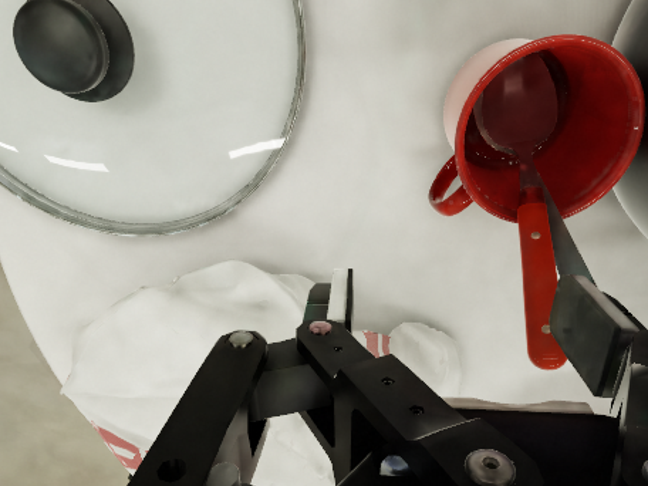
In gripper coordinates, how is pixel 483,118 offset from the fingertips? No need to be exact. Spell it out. Four centimetres to the right / four centimetres up / fifteen centimetres forward
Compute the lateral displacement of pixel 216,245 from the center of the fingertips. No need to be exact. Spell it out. Fourteen centimetres to the left
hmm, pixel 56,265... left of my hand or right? Left
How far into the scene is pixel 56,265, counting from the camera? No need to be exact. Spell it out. Thirty-eight centimetres
